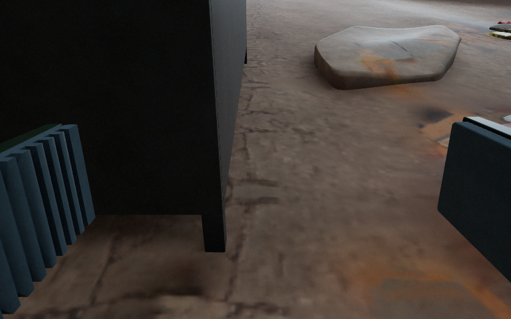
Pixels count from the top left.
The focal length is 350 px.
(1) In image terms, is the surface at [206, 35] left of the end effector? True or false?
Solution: true
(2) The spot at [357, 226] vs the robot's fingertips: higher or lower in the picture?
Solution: lower
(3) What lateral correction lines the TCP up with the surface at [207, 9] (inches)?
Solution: 2.6 in to the left
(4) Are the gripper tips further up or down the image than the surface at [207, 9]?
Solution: down
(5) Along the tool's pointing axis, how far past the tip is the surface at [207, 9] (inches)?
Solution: 17.0 in
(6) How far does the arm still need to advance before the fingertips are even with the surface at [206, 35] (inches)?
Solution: 17.3 in
